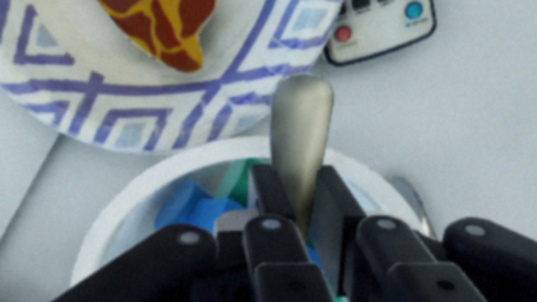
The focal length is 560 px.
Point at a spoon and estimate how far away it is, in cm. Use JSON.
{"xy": [311, 116], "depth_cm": 15.4}
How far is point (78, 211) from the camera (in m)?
0.28
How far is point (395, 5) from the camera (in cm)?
23.7
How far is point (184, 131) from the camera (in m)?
0.23
